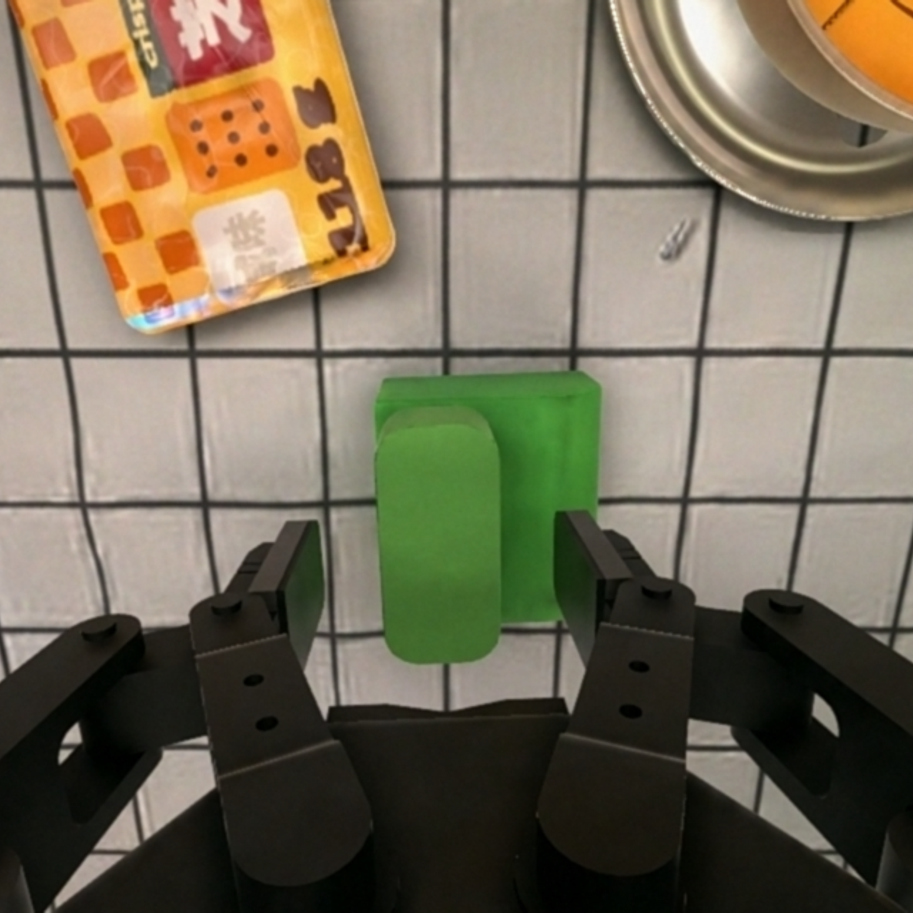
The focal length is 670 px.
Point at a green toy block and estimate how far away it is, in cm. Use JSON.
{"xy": [471, 545], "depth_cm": 15.9}
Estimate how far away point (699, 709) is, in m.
0.11
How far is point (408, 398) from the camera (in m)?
0.17
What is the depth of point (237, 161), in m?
0.17
